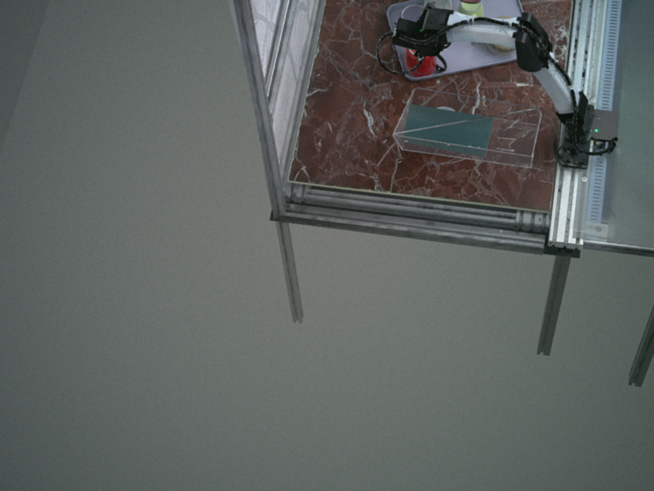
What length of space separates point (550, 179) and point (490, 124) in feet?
1.297

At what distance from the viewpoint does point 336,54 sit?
3.967 meters

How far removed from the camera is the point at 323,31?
4006mm

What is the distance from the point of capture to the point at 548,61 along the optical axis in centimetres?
350.9

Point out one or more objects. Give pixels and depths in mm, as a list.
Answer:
- clear bin [514, 117]: 3420 mm

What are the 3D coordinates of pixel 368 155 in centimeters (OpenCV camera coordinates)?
(11.2, -24.3, 380.7)

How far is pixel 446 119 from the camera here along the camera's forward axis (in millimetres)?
3435

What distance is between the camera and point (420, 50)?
3.577m

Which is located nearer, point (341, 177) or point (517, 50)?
point (517, 50)

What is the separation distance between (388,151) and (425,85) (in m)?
0.238

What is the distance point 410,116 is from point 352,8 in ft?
2.333

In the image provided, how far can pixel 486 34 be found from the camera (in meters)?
3.460

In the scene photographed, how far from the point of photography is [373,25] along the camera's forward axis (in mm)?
4008

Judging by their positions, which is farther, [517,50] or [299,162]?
[299,162]

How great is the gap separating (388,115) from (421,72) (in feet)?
0.507

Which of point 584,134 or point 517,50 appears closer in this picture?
point 517,50

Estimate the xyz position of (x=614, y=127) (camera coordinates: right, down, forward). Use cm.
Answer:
(77.7, -31.8, 379.2)

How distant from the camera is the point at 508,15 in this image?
3996 millimetres
